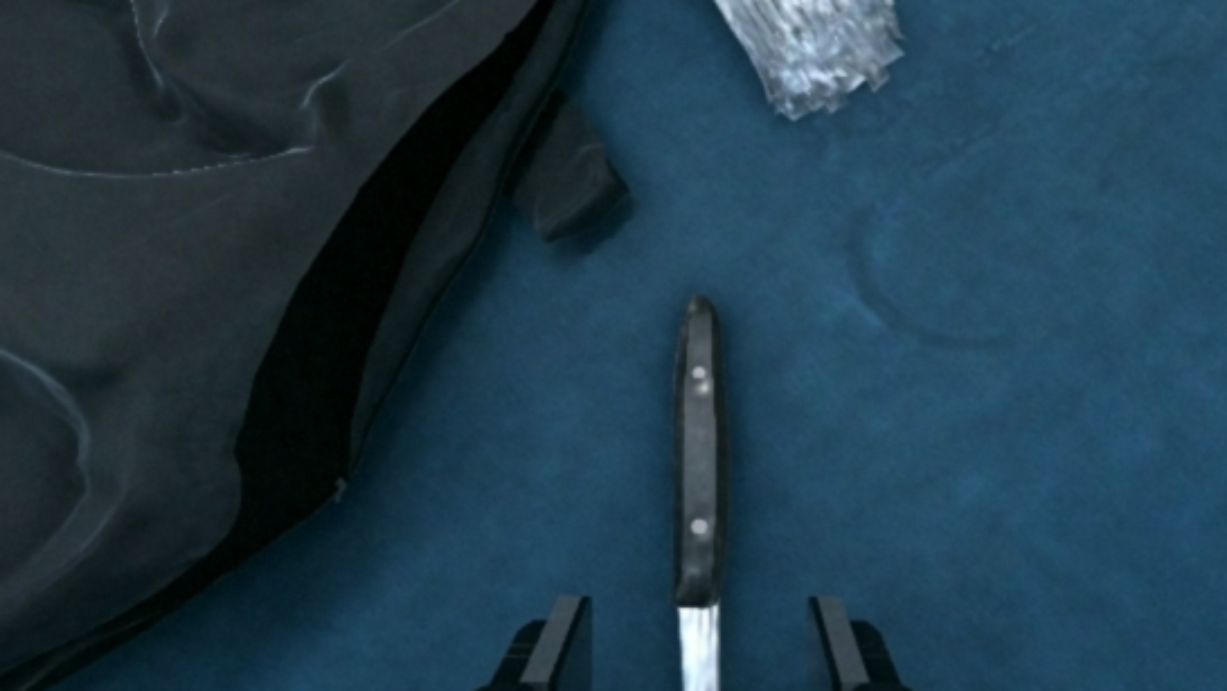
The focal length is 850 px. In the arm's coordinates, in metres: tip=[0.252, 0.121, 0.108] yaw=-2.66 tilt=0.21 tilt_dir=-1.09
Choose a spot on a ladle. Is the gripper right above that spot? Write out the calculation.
Ladle: at (701, 647)
Spot straight below the gripper: (706, 564)
Offset right in the image ≈ -0.002 m
Offset up in the image ≈ -0.026 m
Image right, in the arm's axes = (cos(yaw), sin(yaw)) = (cos(-2.66), sin(-2.66)) = (-0.886, -0.463)
Image up, in the arm's axes = (-sin(yaw), cos(yaw)) = (0.463, -0.886)
Move = offset right · image right + offset up · image up = -0.002 · (-0.886, -0.463) + (-0.026) · (0.463, -0.886) = (-0.010, 0.024) m
Target = tip + move = (0.252, 0.121) + (-0.010, 0.024) = (0.242, 0.145) m
Length of the move = √((-0.010)² + 0.024²) = 0.026 m
Lined up (within 0.02 m)? 0.026 ≥ 0.02, so no
